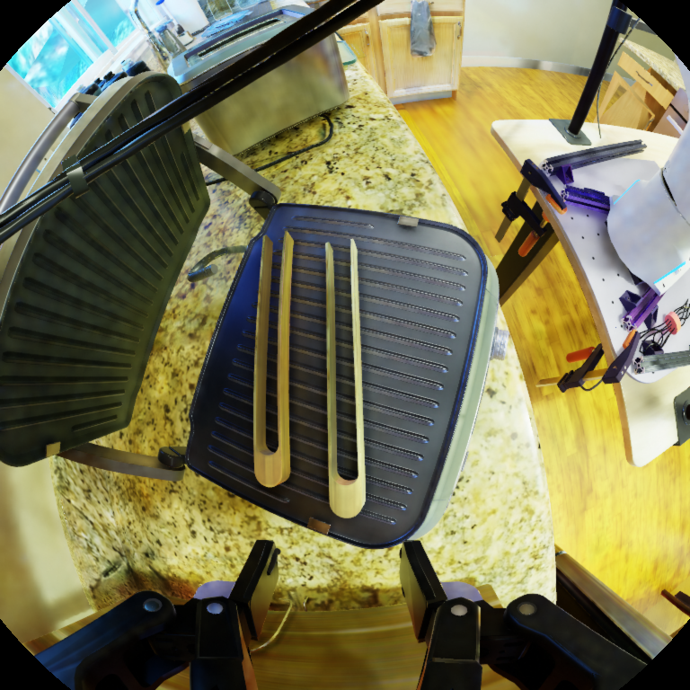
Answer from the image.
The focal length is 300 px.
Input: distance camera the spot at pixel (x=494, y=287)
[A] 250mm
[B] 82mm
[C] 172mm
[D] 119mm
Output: [A] 250mm
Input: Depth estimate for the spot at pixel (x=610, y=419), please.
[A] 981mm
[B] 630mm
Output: [A] 981mm
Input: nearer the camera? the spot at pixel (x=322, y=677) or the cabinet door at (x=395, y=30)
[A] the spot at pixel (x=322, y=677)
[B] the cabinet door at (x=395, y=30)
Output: [A] the spot at pixel (x=322, y=677)
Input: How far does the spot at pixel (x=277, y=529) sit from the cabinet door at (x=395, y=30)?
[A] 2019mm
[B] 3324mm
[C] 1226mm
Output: [A] 2019mm
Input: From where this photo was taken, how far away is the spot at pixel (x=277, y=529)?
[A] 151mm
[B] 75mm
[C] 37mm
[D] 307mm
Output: [D] 307mm
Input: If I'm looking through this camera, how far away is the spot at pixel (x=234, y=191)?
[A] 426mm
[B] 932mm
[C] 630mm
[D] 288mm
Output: [A] 426mm
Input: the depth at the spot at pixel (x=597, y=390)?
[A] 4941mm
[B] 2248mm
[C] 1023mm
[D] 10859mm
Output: [C] 1023mm
